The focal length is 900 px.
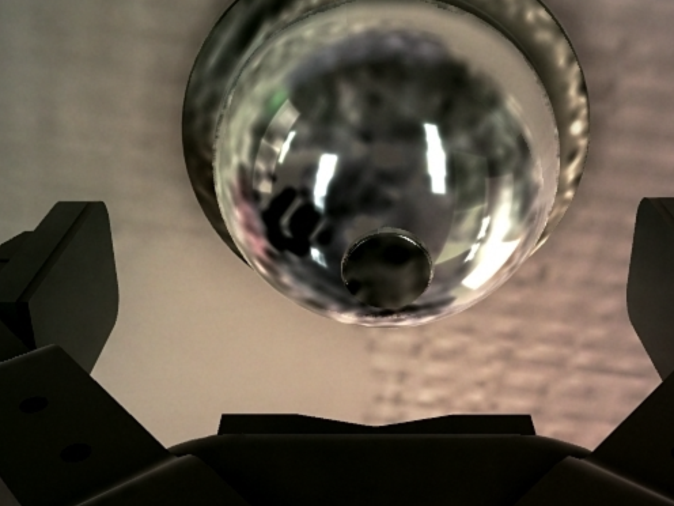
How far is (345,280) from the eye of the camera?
5.84 inches

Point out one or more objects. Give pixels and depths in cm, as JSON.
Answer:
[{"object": "silver call bell", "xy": [333, 192], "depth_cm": 15.5}]

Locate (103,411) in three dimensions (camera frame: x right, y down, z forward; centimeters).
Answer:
(-2.1, 1.4, 8.0)

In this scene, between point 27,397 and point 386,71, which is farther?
point 386,71

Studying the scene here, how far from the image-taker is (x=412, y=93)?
15.0cm

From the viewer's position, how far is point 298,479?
0.080 meters

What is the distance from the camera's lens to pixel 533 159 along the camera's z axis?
0.525 ft

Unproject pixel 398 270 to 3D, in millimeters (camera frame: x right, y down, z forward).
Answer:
(10, 3, 147)

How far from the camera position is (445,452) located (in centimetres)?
8.3

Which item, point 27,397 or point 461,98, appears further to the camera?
point 461,98

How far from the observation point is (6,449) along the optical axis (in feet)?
0.246

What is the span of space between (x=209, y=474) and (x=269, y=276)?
0.106m

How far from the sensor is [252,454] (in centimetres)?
8.4

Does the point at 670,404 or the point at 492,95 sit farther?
the point at 492,95

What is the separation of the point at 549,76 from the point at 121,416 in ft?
0.402

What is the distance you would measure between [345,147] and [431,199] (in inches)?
0.68

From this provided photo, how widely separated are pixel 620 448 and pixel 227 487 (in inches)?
1.27

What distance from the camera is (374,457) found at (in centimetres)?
8.3
